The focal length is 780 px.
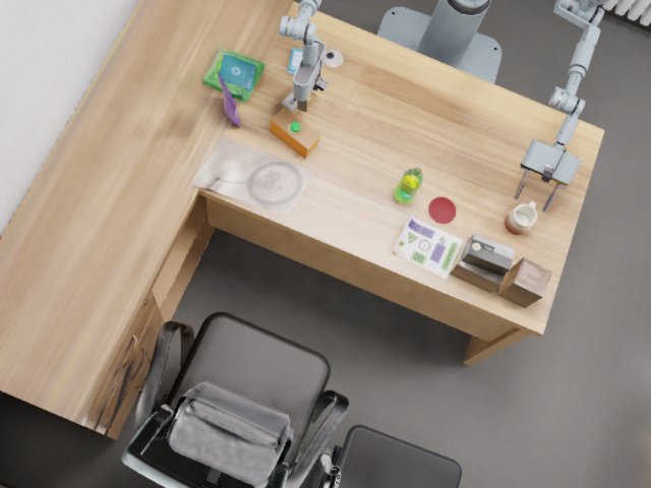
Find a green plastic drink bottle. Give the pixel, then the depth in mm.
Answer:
[408,186], 2315 mm

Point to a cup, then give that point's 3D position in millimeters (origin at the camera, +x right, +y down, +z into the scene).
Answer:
[526, 216], at (634, -88, 2470)

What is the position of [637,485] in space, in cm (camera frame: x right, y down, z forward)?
(119.7, 92.8, 300.6)

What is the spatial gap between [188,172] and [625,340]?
1.912 metres

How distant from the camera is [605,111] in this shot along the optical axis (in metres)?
3.498

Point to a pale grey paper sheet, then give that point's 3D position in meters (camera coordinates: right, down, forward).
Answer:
(257,167), at (-0.210, -0.238, 2.428)

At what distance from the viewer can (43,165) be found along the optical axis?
2.384m

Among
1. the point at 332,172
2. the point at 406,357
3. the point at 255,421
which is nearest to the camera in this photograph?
the point at 255,421

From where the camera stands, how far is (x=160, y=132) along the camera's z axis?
7.970ft

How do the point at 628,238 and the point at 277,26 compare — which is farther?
the point at 628,238

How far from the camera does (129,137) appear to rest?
241.3cm

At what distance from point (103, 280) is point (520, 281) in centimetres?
120.6

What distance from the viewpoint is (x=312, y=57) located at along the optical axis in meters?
2.129

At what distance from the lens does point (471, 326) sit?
106.75 inches

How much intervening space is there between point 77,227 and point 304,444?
119.5cm

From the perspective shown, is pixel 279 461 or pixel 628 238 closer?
pixel 279 461

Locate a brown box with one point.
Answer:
(518,283)

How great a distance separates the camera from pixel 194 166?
2.408 m

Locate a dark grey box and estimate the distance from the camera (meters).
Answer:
(491, 256), 2.249 meters

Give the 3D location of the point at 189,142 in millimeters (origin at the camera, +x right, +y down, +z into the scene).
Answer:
(-421, -314, 2430)

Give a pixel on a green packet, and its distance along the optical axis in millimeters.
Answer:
(213, 73), 2477 millimeters

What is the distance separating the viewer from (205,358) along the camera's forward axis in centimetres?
255.6

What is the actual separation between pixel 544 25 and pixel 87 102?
7.132ft
